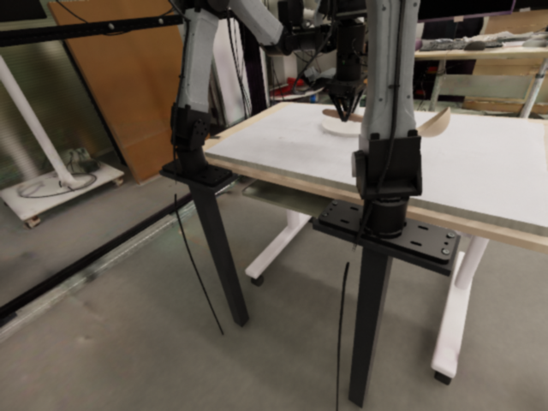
Answer this for the image: the spot at pixel (423, 121) closer to the camera than the spot at pixel (235, 323)?
yes

Tell me the distance between the camera and the spot at pixel (320, 272). Answer in m. Leave out the unit.
1.226

Which is the more faraway one, the spot at pixel (147, 95) or the spot at pixel (497, 207)?
spot at pixel (147, 95)

I want to know how far the spot at pixel (354, 317) is from the camera. Answer in m. Leave out the unit.
1.036

Find the depth of the spot at pixel (510, 158). Answer in m. Leave out the unit.
0.605

